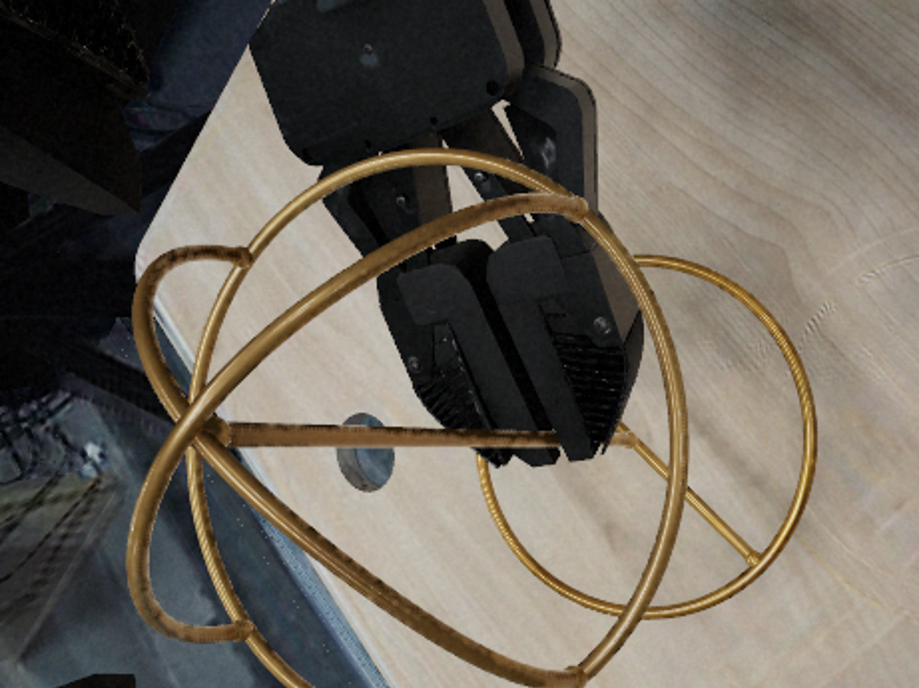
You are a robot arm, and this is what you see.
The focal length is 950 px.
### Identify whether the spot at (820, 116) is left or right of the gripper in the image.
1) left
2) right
2

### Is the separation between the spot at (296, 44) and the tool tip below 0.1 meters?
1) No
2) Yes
1

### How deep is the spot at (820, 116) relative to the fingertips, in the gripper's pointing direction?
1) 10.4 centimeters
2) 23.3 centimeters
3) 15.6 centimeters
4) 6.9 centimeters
2

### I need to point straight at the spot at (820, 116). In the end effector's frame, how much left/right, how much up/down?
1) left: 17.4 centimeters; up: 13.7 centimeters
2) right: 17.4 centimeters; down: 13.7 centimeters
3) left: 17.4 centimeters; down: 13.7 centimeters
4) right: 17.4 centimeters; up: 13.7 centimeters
4

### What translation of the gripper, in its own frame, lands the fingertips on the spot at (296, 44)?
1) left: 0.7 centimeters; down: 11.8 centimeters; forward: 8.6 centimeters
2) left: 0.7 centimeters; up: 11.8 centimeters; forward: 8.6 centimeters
2

